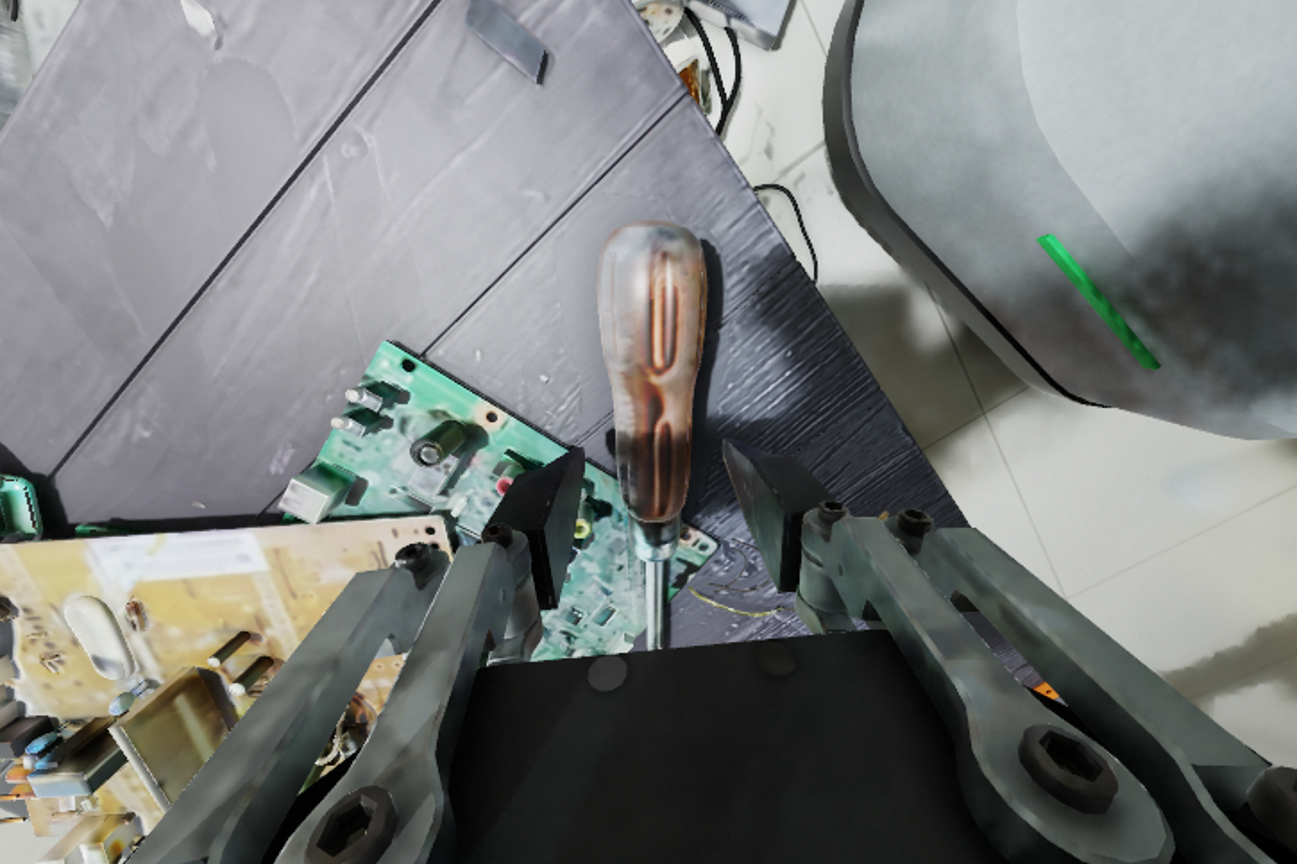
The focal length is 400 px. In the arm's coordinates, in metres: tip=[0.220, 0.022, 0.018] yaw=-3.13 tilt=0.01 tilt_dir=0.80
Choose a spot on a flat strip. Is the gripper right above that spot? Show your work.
Flat strip: pixel (525, 52)
Spot straight below the gripper: (652, 434)
Error right in the image ~ -0.032 m
Error up in the image ~ 0.117 m
Image right, in the arm's axes = (cos(yaw), sin(yaw)) = (cos(-3.13), sin(-3.13)) = (-1.000, -0.012)
Image up, in the arm's axes = (-sin(yaw), cos(yaw)) = (0.012, -1.000)
Move = error right * image right + error up * image up = -0.032 * (-1.000, -0.012) + 0.117 * (0.012, -1.000) = (0.033, -0.117) m
New position = tip + move = (0.220, 0.022) + (0.033, -0.117) = (0.253, -0.095) m
Distance to move = sqrt(0.033**2 + (-0.117)**2) = 0.122 m
Lined up (within 0.02 m)? 0.122 >= 0.02, so no
